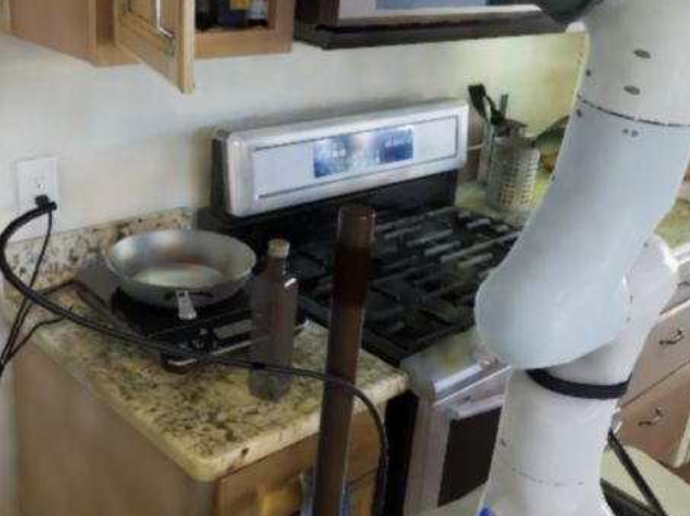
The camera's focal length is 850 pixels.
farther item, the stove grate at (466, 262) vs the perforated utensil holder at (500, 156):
the perforated utensil holder
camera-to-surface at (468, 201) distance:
2.33 metres
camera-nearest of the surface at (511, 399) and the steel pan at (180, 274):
the surface at (511, 399)
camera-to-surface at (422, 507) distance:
1.51 metres
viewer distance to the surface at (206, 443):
1.20 metres
